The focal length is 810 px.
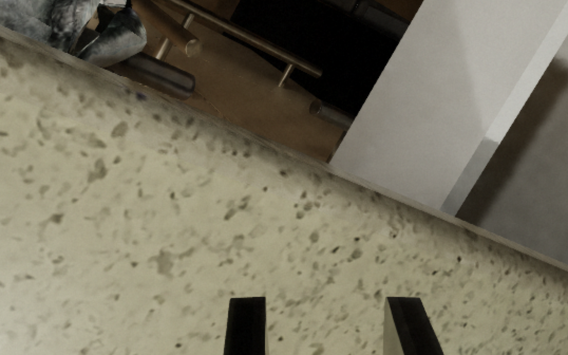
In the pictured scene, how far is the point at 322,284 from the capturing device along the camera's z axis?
11.80 inches

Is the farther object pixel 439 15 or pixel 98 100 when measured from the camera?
pixel 439 15

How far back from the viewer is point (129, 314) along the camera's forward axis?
0.869 feet

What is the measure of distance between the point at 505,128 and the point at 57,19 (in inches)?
8.48

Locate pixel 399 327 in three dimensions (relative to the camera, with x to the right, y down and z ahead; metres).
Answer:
(0.021, 0.027, 0.149)

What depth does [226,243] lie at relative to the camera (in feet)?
0.89

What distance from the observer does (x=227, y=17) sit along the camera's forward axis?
119.5 cm

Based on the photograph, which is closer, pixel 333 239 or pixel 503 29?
pixel 333 239

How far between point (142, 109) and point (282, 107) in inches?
18.84

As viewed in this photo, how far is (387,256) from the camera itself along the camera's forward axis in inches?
12.18

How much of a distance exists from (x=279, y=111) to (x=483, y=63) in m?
0.30

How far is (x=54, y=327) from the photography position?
9.98 inches

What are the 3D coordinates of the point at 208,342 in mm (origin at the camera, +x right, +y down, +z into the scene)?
(-26, 58, 286)

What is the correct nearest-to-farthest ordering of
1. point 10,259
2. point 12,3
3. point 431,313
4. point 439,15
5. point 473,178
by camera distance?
point 10,259 → point 12,3 → point 431,313 → point 473,178 → point 439,15

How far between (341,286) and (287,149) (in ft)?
0.19

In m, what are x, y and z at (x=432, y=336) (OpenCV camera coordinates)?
(0.026, 0.028, 0.146)

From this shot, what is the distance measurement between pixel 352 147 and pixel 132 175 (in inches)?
8.78

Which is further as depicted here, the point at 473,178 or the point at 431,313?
the point at 473,178

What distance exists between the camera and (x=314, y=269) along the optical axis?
11.60 inches

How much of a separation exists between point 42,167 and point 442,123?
23.0 centimetres

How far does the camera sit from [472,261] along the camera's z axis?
0.34m

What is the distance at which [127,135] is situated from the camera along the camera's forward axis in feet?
0.78

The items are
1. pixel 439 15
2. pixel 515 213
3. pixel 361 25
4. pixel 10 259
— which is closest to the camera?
pixel 10 259
